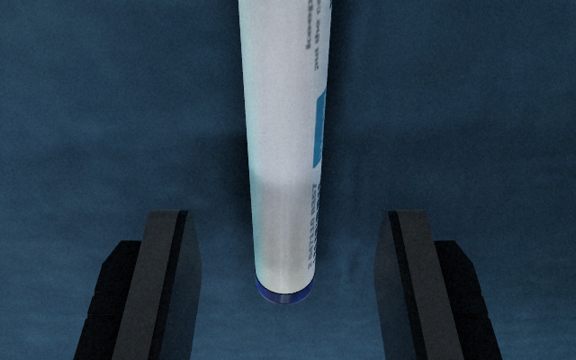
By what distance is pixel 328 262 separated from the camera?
0.144 metres

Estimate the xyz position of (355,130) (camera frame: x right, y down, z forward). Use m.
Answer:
(0.013, -0.010, 0.112)

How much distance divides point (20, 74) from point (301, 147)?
54mm

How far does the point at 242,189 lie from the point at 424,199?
0.135 feet

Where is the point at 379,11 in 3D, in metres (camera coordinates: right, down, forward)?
(0.015, -0.028, 0.094)

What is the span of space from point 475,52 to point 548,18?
0.013 m

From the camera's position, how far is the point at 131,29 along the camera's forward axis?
0.096 meters

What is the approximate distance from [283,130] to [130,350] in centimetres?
4.1

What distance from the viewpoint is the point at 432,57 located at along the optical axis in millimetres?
100

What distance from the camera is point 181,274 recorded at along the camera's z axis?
0.092 meters

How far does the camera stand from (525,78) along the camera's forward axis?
103 millimetres

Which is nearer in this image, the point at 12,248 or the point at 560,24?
the point at 560,24

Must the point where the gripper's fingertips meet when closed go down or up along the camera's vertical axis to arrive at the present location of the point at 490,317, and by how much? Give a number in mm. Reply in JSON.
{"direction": "down", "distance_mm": 24}

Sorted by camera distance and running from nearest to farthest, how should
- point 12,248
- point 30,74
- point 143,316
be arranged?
point 143,316 → point 30,74 → point 12,248

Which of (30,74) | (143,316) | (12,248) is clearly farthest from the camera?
(12,248)

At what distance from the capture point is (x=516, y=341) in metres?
0.172

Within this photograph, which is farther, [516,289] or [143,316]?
[516,289]

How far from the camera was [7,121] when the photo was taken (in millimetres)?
111

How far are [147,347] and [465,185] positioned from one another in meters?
0.077

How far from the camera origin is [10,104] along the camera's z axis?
0.108 m

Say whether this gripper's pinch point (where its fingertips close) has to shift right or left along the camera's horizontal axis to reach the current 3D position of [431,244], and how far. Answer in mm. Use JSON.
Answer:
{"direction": "right", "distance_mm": 24}

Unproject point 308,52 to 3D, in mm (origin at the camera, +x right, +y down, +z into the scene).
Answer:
(3, -19, 83)

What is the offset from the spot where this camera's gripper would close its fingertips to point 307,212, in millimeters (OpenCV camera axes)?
(4, -9, 8)

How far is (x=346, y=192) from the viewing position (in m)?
0.125

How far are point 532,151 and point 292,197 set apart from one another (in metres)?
0.052

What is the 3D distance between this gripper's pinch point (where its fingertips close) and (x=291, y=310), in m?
0.062

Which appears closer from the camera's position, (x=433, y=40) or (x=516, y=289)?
(x=433, y=40)
